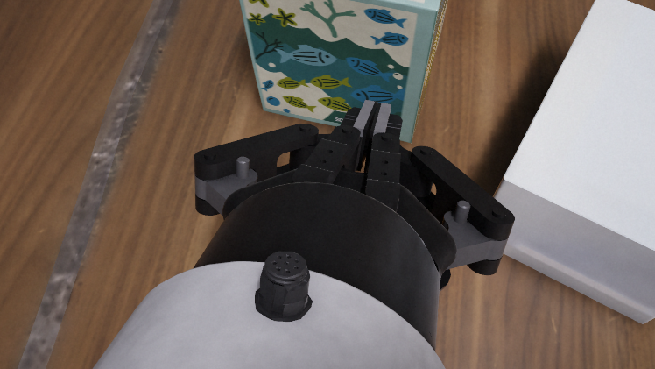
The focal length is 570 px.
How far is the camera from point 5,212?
38.0 cm

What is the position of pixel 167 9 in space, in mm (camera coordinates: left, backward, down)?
(131, -466, -144)

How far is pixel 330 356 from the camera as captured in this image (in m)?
0.10

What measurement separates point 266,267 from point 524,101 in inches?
13.92

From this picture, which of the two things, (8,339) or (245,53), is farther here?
(245,53)

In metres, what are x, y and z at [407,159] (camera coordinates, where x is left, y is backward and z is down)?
(-0.035, -0.247, -0.011)

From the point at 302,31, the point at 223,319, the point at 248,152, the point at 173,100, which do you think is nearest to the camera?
the point at 223,319

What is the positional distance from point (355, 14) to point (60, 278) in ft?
0.80

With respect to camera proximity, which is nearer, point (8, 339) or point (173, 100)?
point (8, 339)

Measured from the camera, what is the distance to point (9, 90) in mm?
428

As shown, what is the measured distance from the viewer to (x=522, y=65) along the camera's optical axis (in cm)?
43.1

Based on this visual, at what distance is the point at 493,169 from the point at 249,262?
0.30 metres

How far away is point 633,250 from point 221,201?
20.7 centimetres

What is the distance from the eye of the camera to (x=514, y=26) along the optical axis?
1.476 ft

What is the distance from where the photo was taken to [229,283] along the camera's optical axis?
0.390 feet

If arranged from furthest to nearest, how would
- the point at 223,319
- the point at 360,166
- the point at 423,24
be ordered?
the point at 423,24 > the point at 360,166 > the point at 223,319

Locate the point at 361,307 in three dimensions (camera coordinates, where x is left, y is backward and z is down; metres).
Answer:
(-0.007, -0.119, 0.026)

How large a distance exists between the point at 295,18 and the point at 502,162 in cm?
17.4

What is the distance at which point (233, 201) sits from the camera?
0.20 m

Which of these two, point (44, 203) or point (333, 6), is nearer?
point (333, 6)

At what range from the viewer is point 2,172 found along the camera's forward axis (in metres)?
0.40

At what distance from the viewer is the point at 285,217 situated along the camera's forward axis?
0.15m

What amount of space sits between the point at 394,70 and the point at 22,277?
0.870 ft
